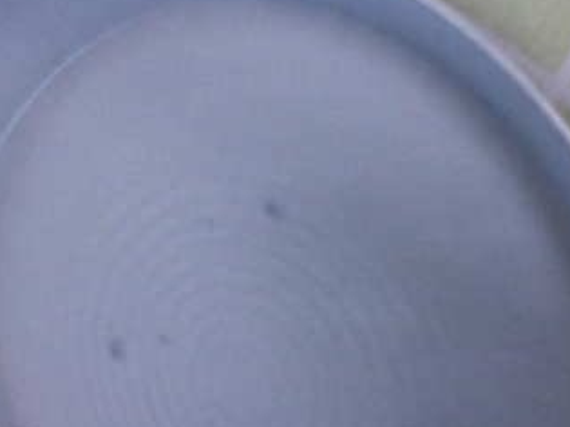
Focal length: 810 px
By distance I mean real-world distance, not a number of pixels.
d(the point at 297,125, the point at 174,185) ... 0.03 metres
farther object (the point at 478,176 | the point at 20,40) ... the point at 20,40
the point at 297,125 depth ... 0.16 metres
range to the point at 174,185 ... 0.18 metres
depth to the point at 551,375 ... 0.14 metres
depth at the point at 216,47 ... 0.17 metres
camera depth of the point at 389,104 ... 0.15 metres
